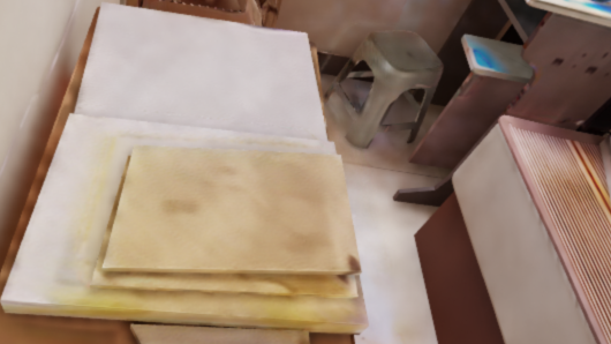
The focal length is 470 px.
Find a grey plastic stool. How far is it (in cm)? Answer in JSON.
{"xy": [389, 66], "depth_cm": 141.4}
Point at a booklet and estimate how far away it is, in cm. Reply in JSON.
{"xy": [273, 221], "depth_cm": 41.8}
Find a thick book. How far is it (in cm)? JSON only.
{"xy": [92, 158], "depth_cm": 42.9}
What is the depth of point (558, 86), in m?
1.119
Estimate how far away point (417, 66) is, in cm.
143.2
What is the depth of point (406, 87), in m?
1.446
